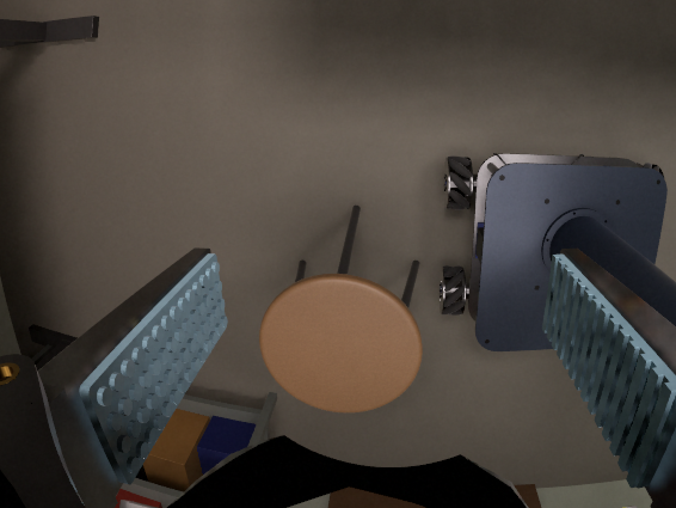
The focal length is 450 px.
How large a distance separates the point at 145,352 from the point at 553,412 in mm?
1725

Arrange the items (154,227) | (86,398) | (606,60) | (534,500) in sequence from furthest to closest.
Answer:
(534,500), (154,227), (606,60), (86,398)

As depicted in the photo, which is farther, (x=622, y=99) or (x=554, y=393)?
(x=554, y=393)

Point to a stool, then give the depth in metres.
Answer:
(331, 318), 0.883 metres

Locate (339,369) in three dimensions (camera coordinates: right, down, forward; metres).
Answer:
(0.001, 0.243, 0.927)

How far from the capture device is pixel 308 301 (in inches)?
34.46

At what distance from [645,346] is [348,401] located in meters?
0.946

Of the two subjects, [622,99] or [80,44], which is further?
[80,44]

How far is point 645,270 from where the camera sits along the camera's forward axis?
25.08 inches

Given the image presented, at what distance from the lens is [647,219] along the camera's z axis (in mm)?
920

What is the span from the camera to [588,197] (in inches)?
36.41

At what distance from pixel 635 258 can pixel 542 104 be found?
596 millimetres

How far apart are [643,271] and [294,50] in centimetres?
100.4

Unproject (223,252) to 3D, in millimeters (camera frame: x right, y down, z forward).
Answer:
(-359, 0, 1395)

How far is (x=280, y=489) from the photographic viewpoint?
0.054 ft

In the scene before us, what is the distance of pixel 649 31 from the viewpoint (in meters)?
0.964

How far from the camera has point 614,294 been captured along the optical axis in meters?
0.079

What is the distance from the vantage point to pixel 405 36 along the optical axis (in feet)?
3.568
